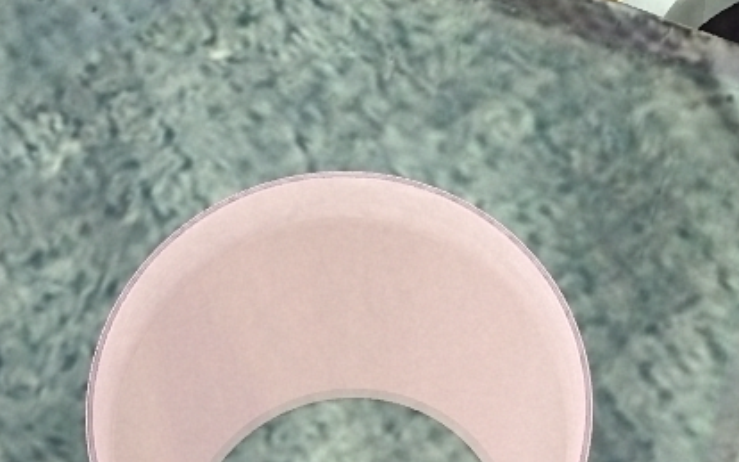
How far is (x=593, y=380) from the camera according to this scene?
0.682m

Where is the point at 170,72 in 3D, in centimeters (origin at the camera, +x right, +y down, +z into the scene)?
(-3.5, -2.8, 71.1)

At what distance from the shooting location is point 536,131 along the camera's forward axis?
2.300ft

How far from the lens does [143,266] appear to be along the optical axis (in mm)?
614

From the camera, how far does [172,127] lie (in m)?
0.706

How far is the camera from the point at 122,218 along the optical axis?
27.57 inches

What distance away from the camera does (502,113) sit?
0.703m

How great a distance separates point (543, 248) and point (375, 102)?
40 millimetres

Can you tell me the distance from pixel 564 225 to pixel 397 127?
3.5 centimetres

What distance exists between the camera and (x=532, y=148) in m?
0.700

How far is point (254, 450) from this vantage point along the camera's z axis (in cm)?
68.2

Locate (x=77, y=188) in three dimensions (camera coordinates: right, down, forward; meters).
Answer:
(-0.050, -0.007, 0.703)

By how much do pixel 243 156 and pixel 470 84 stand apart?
0.135ft

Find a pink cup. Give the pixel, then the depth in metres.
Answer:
(329,309), 0.656 metres

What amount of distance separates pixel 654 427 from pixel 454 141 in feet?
0.207
